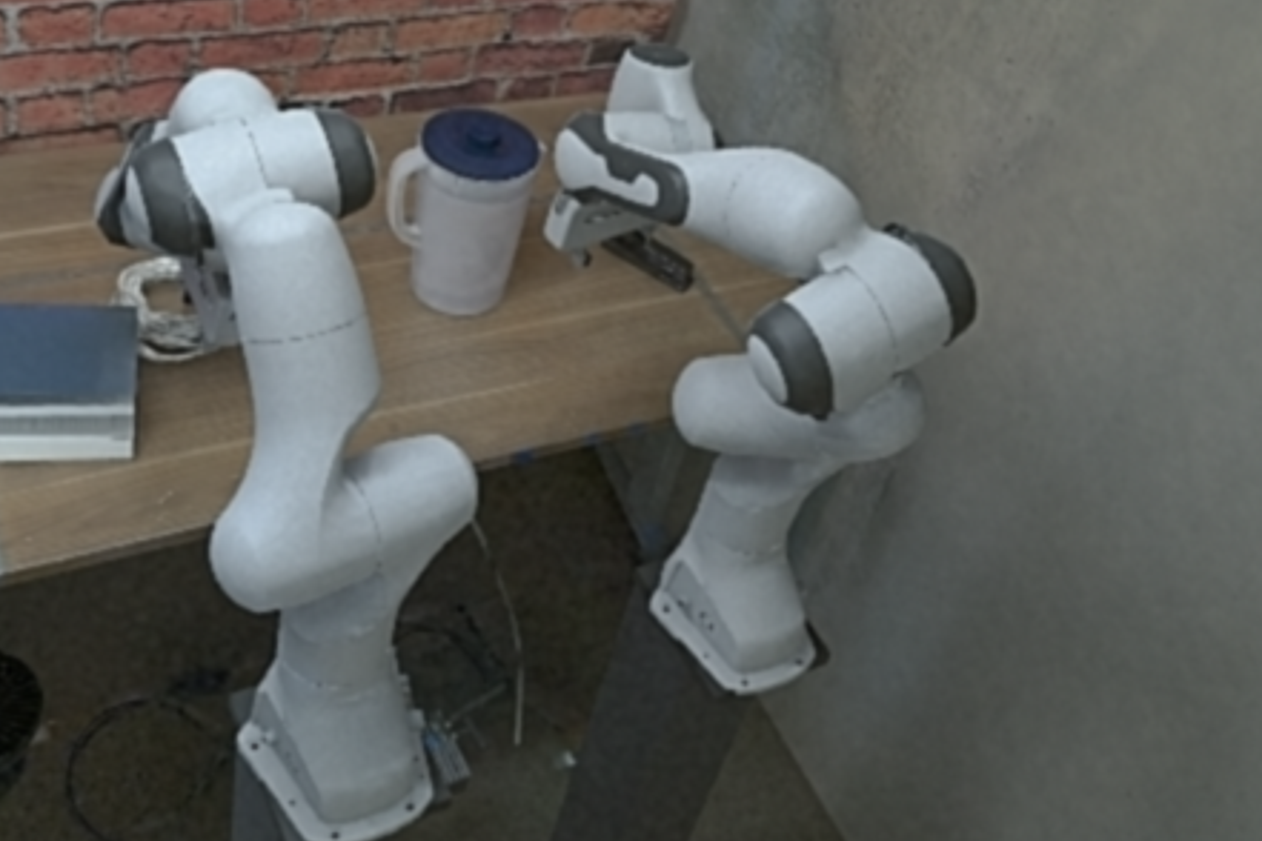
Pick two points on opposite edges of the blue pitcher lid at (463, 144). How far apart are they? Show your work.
Real size ≈ 15.5 cm
Endpoints: (421, 144), (537, 144)
Size in the image = 537 - 421 = 116 px
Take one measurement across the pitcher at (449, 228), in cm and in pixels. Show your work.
Real size ≈ 17.5 cm
Endpoints: (389, 215), (517, 243)
Size in the image = √((517 - 389)² + (243 - 215)²) = 131 px
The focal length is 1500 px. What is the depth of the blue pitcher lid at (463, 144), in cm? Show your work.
Distance from the camera = focal length × real size / size in the image = 1500 × 15.5 / 116 = 200.4 cm
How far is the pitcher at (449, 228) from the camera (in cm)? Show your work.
Distance from the camera = focal length × real size / size in the image = 1500 × 17.5 / 131 = 200.4 cm
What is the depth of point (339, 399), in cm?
131.8
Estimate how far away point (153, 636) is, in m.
2.619
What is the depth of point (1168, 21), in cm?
177.0
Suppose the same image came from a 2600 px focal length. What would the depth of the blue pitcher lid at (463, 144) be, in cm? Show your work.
Distance from the camera = focal length × real size / size in the image = 2600 × 15.5 / 116 = 347.4 cm
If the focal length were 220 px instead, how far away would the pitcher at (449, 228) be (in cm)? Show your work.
Distance from the camera = focal length × real size / size in the image = 220 × 17.5 / 131 = 29.4 cm
